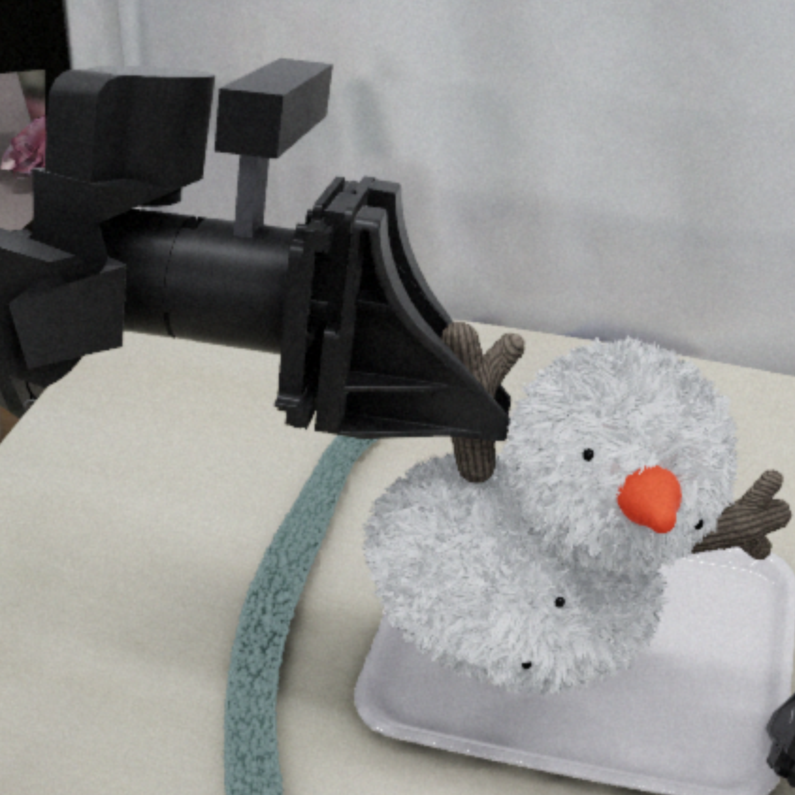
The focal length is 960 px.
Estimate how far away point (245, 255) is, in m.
0.384
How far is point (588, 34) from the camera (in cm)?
64.8
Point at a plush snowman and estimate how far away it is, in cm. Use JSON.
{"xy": [639, 424], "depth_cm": 38.4}
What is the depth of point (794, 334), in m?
0.802
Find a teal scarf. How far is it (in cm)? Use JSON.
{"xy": [277, 598], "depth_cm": 61.9}
